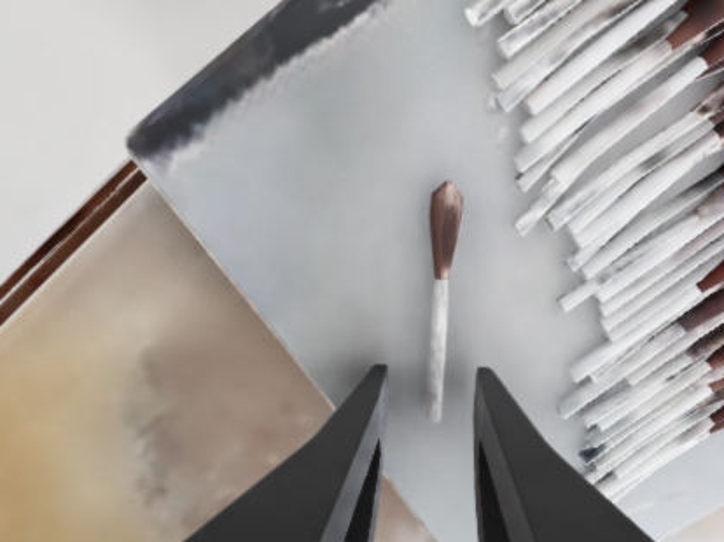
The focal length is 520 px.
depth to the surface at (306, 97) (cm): 9
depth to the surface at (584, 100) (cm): 9
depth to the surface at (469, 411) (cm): 12
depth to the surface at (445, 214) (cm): 9
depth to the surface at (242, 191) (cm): 9
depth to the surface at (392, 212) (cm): 10
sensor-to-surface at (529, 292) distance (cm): 11
